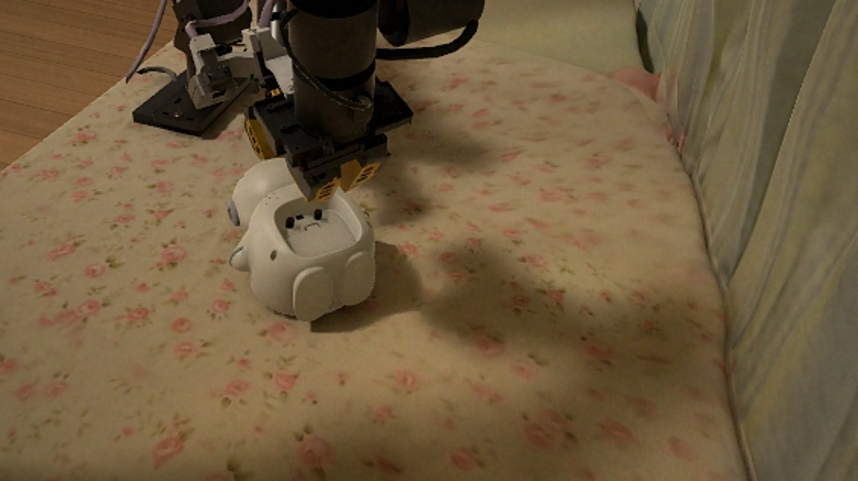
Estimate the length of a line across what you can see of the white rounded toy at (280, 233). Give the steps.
Physical size: about 16.6 cm
Endpoints: (228, 206), (373, 284)
Size in the image = sqrt((373 - 228)^2 + (284 - 206)^2) = 165 px
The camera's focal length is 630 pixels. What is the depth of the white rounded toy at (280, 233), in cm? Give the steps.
Distance from the camera = focal length * physical size / size in the image = 630 * 16.6 / 165 = 63.4 cm
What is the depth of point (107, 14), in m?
2.320
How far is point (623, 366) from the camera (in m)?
0.568
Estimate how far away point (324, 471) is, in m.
0.467
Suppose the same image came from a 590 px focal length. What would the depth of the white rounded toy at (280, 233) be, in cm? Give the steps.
Distance from the camera = focal length * physical size / size in the image = 590 * 16.6 / 165 = 59.4 cm
